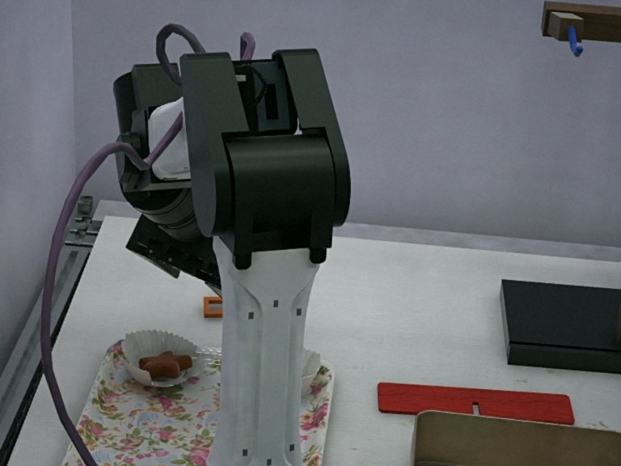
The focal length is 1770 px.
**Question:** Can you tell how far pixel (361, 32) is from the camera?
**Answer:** roughly 1.88 m

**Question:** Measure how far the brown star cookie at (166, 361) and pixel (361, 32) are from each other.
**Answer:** roughly 0.46 m

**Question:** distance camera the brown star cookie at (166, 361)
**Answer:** roughly 1.63 m

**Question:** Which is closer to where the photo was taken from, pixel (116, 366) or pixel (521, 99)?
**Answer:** pixel (116, 366)

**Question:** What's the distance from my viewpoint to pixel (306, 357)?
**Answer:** roughly 1.65 m

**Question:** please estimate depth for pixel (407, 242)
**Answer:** roughly 1.96 m

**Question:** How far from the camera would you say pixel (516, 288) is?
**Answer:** roughly 1.82 m

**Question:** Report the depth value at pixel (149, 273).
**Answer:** roughly 1.84 m

